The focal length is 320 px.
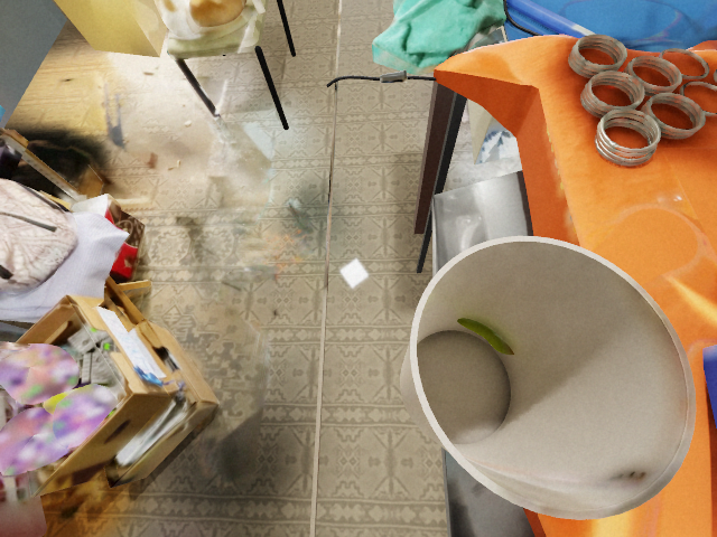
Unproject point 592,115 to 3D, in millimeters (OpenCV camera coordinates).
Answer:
(164, -107, 227)

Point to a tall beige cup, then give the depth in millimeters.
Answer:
(561, 360), 146 millimeters

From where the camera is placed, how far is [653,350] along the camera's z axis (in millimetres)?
97

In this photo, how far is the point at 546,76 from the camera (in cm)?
24.9

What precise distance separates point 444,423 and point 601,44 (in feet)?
0.981

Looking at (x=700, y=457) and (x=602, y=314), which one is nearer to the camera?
(x=602, y=314)

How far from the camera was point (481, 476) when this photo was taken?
0.268 feet

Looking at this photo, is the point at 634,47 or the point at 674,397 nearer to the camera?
the point at 674,397

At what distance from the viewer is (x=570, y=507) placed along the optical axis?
0.260ft

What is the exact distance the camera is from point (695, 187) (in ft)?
0.655

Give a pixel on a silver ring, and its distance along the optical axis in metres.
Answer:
(633, 111), 0.212 metres

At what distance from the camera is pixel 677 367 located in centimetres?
8.9

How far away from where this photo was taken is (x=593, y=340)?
12.3 cm

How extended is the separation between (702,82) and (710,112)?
25mm

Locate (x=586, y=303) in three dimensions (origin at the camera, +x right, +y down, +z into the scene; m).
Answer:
(0.083, 0.013, 0.118)

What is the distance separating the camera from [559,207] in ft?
0.697

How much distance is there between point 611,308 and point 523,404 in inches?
3.81

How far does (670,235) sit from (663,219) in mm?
11

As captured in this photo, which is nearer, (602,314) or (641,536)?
(602,314)
